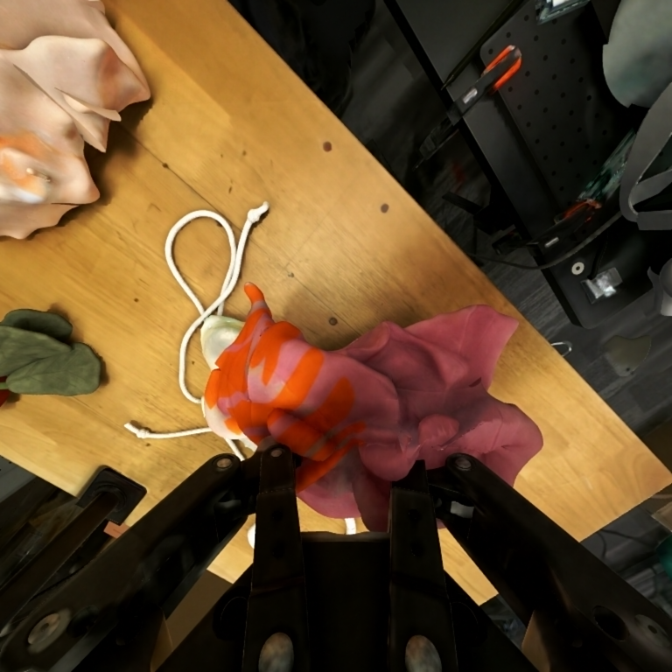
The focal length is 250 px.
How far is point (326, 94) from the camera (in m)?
0.875
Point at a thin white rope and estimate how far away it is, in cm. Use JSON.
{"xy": [237, 256], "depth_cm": 26.6}
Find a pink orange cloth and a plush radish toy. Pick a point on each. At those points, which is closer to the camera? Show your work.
Pink orange cloth: pixel (353, 452), depth ≈ 11.5 cm
Plush radish toy: pixel (73, 367), depth ≈ 29.3 cm
Compare the depths: 11.5 < 29.3
Answer: pink orange cloth
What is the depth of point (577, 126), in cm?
34.9
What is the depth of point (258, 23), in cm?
82.3
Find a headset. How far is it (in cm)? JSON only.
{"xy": [646, 151], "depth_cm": 29.1}
